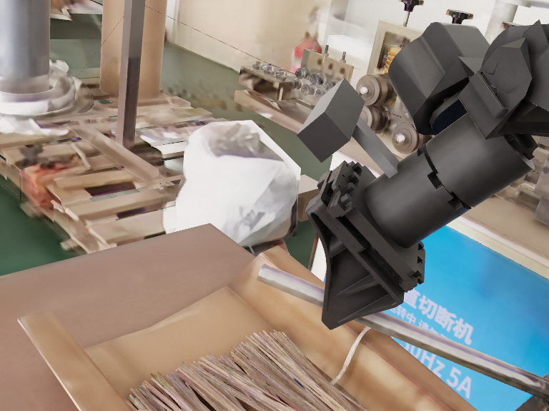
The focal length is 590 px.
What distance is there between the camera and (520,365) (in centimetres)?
105.3

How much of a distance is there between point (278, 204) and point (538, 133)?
52.63 inches

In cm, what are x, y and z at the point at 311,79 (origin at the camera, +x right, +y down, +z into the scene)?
(8.5, -29.2, 136.4)

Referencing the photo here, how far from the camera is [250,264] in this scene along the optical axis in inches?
24.91

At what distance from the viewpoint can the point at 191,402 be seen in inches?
19.03

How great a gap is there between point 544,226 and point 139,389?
33.08 inches

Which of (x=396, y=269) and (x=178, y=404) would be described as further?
(x=178, y=404)

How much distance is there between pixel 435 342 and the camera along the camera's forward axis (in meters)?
0.475

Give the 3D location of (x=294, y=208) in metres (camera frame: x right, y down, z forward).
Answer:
(0.061, 0.010, 1.769)

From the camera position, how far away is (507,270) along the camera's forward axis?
40.93 inches

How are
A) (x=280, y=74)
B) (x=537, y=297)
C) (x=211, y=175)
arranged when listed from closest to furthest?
1. (x=537, y=297)
2. (x=280, y=74)
3. (x=211, y=175)

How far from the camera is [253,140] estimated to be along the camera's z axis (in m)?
1.628

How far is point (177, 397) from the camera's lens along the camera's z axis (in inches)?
19.00

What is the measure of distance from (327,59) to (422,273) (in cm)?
101.3

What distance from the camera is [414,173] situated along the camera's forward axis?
406mm

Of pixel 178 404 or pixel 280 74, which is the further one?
pixel 280 74

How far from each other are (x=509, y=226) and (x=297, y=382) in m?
0.668
